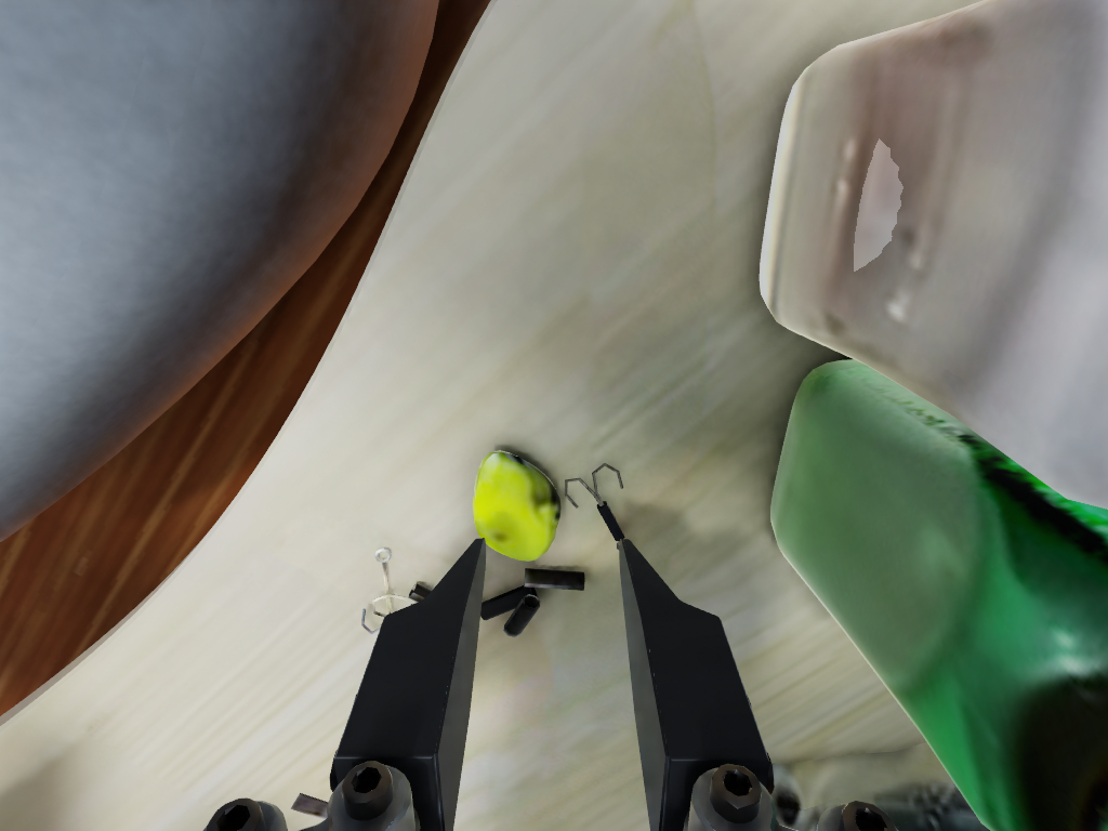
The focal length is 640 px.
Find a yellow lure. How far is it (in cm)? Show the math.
Position in the image: (530, 504)
Edges: (474, 494), (559, 519)
Size in the image = √((559 − 474)² + (519 − 494)²) = 89 px
Real size ≈ 2.3 cm
Distance = focal length × real size ÷ size in the image = 640 × 2.3 ÷ 89 = 16.5 cm
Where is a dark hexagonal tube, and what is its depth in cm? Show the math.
Position in the image: (538, 579)
Edges: (524, 577), (585, 581)
Size in the image = √((585 − 524)² + (581 − 577)²) = 61 px
Real size ≈ 1.6 cm
Distance = focal length × real size ÷ size in the image = 640 × 1.6 ÷ 61 = 16.8 cm
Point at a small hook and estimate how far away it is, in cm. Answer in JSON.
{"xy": [601, 508], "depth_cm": 16.8}
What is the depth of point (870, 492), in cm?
12.3
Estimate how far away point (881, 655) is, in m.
0.121
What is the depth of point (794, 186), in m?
0.124
